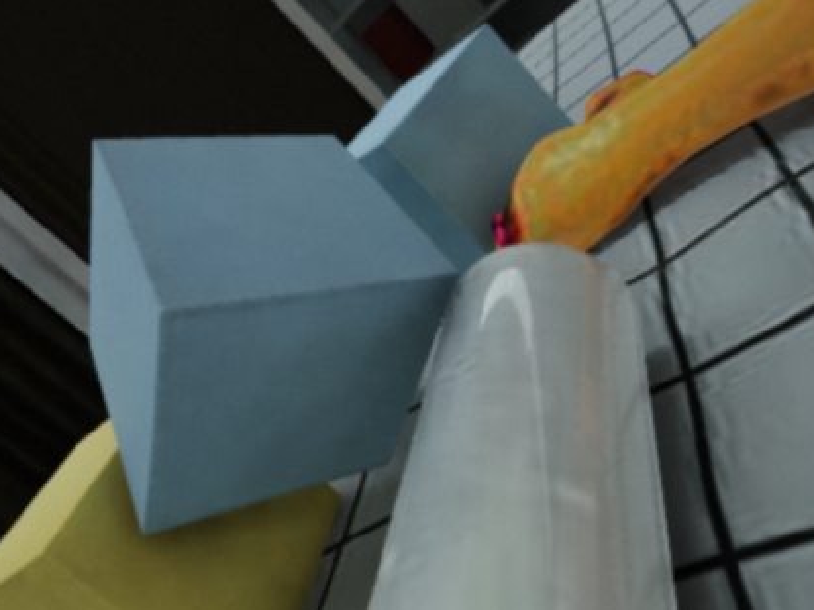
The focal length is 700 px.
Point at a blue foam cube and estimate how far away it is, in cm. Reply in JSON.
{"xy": [212, 312], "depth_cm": 13.7}
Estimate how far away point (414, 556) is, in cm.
10.0
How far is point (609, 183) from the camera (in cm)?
21.8
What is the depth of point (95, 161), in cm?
17.9
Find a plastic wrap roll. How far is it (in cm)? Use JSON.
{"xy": [524, 536], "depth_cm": 9.5}
